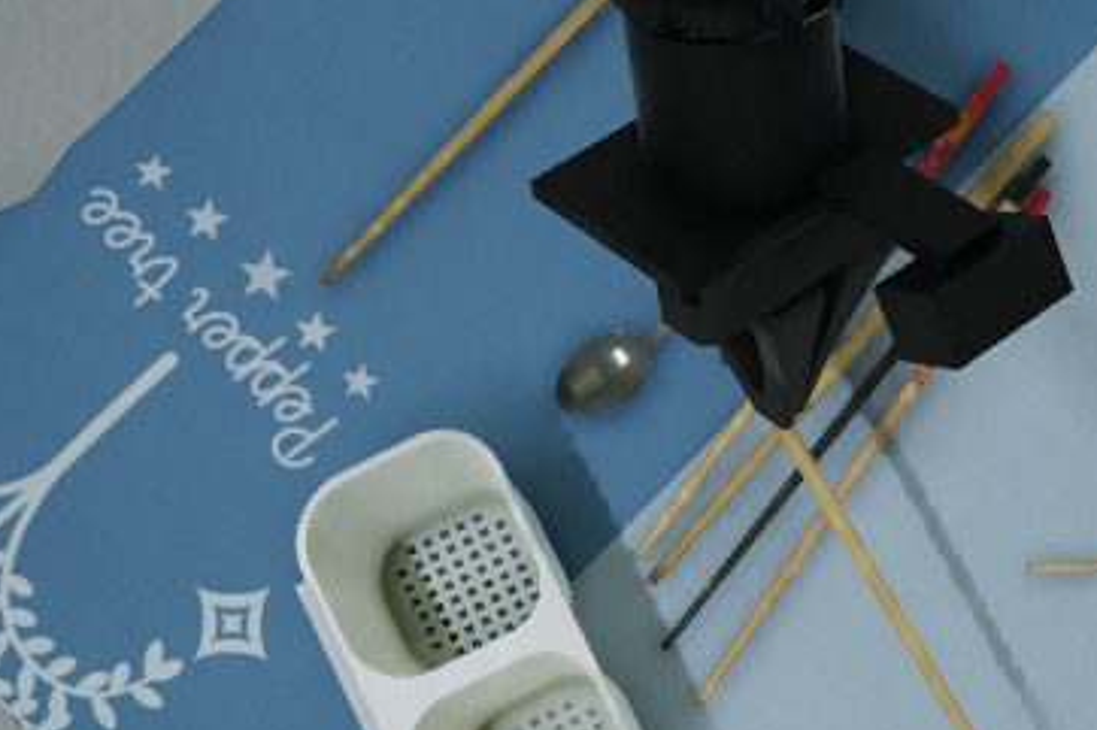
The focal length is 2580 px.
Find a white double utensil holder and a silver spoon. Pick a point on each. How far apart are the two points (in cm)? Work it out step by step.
White double utensil holder: pixel (419, 695), depth ~ 84.1 cm
Silver spoon: pixel (601, 386), depth ~ 97.0 cm
Gap across the image ~ 11.7 cm
Depth gap = 97.0 - 84.1 = 12.9 cm
Straight-line distance = sqrt(gap across the image**2 + depth gap**2) = sqrt(11.7**2 + 12.9**2) = 17.4 cm
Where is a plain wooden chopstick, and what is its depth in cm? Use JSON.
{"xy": [753, 464], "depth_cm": 96.3}
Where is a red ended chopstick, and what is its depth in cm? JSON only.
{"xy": [807, 458], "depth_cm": 78.7}
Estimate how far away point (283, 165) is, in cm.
98.5
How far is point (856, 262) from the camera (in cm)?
72.0
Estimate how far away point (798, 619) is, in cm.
96.2
